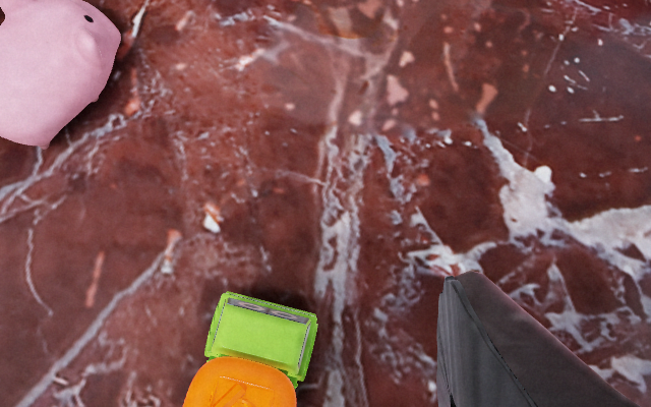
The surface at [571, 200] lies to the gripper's right.
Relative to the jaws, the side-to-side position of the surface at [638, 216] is 107 mm right.
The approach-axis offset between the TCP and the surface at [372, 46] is 157 mm.
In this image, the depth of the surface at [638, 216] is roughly 229 mm.
